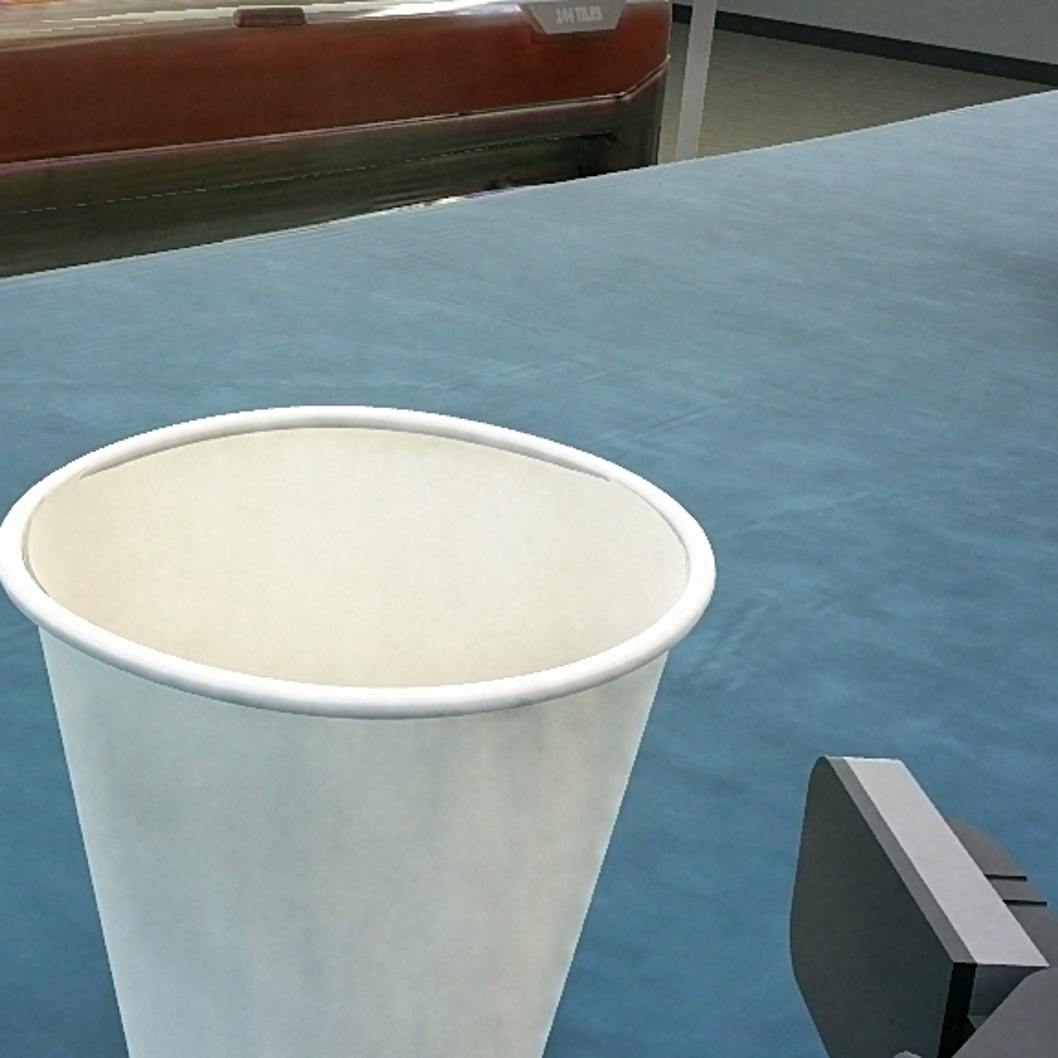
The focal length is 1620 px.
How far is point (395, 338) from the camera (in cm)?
51.7
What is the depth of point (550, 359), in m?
0.508
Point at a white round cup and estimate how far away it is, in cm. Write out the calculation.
Pixel: (397, 873)
Edges: (61, 731), (642, 731)
Apparent span = 642 - 61 = 581 px
Actual span ≈ 5.8 cm
Distance = focal length · actual span / apparent span = 1620 · 5.8 / 581 = 16.2 cm
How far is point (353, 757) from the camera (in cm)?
14.6
